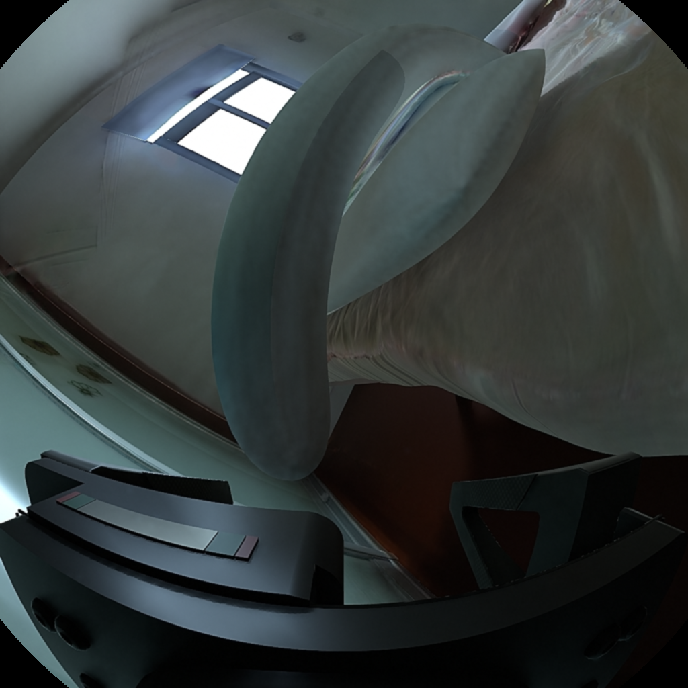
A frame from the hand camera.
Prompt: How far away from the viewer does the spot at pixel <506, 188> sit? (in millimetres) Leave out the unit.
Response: 132

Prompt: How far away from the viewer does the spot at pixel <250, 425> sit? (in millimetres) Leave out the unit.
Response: 100

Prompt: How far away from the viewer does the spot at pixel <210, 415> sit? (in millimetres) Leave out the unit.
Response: 1265

